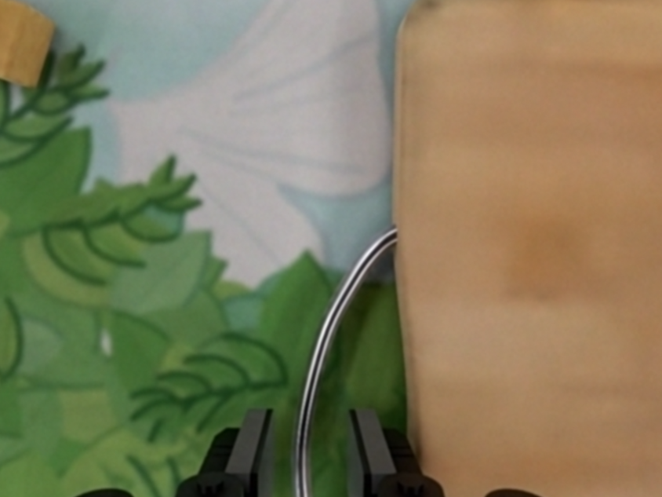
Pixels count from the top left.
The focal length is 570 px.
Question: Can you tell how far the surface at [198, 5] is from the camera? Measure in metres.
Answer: 0.152 metres

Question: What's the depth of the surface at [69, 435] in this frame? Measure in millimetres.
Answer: 163 millimetres

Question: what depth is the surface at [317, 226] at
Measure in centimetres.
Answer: 16.0 centimetres

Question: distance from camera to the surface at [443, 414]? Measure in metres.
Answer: 0.148 metres

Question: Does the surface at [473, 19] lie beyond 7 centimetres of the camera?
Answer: yes

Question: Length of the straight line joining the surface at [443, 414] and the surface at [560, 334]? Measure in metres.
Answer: 0.036 metres

